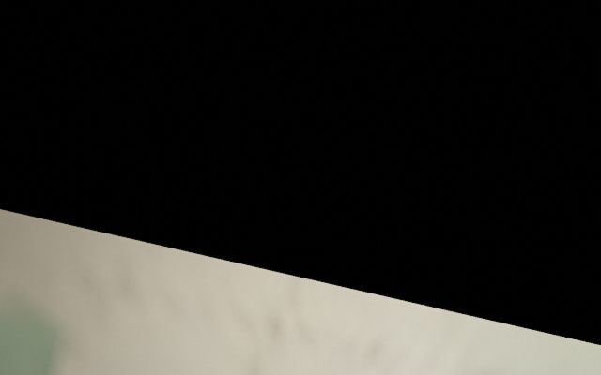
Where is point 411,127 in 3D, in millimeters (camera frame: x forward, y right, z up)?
(1842, 400, 218)

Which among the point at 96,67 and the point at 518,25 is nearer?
the point at 518,25

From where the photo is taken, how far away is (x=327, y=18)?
5.673 ft

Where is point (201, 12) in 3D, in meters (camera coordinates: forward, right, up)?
(1.839, -0.356, 0.629)

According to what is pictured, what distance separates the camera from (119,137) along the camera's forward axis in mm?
2222

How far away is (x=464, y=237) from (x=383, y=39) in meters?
0.84

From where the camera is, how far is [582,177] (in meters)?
1.77

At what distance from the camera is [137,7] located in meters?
1.89

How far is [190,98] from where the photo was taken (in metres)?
2.03

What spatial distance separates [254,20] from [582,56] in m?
1.07

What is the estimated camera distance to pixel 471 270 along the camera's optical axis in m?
2.08

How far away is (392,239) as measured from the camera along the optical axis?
2.11 metres

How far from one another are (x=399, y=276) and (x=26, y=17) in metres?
1.86

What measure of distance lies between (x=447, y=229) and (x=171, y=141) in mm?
1187

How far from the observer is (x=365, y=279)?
7.385ft

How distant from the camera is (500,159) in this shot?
1.81 metres

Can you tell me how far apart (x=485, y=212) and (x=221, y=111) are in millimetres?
1088

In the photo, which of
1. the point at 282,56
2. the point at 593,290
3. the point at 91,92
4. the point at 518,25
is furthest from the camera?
the point at 91,92

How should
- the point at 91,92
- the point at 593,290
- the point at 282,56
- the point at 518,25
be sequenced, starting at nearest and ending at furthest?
the point at 518,25
the point at 282,56
the point at 593,290
the point at 91,92

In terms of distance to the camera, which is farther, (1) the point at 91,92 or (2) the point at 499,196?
(1) the point at 91,92

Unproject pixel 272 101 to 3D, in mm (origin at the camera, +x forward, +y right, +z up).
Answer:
(1939, -105, 325)

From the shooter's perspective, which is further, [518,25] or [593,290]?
[593,290]

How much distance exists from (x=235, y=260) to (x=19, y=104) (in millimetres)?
1191
